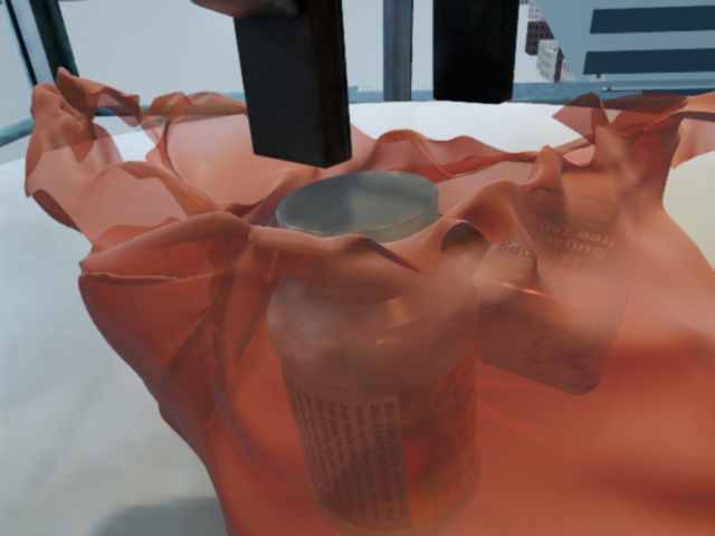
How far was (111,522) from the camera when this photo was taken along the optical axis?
0.168 metres

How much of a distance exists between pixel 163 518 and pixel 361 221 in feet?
0.407

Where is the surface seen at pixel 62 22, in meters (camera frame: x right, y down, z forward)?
(-0.719, -0.597, 1.268)

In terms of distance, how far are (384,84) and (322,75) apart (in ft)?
4.132

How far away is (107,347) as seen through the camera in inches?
9.90

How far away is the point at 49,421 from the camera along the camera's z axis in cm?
20.9

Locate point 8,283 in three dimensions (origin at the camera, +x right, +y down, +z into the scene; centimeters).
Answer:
(-21.0, 0.9, 31.3)

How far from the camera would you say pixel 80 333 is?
0.864 ft

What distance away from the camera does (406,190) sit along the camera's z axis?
0.126m

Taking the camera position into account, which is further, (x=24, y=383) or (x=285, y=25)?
(x=24, y=383)

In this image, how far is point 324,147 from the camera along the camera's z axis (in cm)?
9.1

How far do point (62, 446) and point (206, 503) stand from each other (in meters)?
0.067

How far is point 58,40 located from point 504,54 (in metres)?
1.469

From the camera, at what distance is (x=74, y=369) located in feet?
0.781

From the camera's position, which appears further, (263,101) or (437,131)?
(437,131)

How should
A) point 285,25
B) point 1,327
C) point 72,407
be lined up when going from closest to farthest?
point 285,25
point 72,407
point 1,327

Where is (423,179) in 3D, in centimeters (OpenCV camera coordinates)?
(1.7, -2.2, 13.2)

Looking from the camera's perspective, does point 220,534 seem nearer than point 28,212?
Yes

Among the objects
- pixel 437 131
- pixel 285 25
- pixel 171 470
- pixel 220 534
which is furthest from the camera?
pixel 437 131

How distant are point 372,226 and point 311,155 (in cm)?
2.3

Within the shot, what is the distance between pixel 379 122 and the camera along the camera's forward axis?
2.124ft

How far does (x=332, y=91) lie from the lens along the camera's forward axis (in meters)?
0.089
